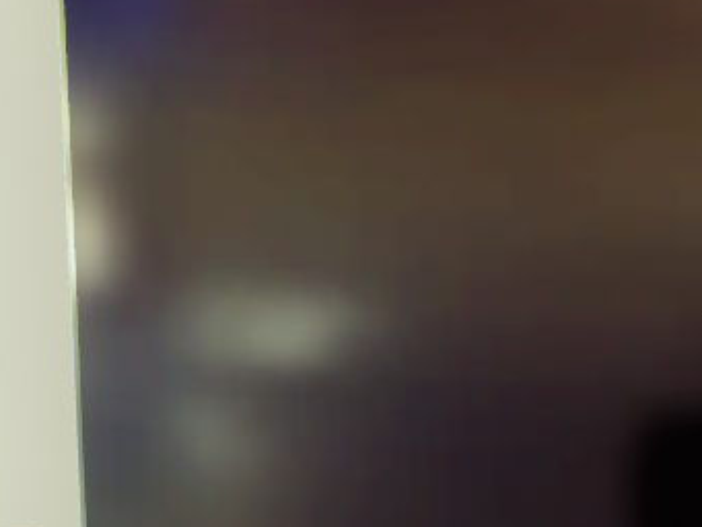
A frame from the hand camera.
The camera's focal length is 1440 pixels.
Quick check: how far is the surface at <229, 305> from the surface at <604, 369>?
~3.5cm
Find the depth of the surface at <604, 369>.
~11.1cm
How far is the surface at <606, 311> from where the picture was taken?
~11.1cm
Find the distance between the surface at <229, 305> and the camera.
~12.8cm
Tell me if the surface at <630, 202> is beyond 6cm from the camera. (Y/N)
Y
At what distance from the camera does the surface at <486, 375> appear?
~11.6cm
The surface at <653, 221> is it farther from camera than the surface at <112, 110>? (Y/N)
N
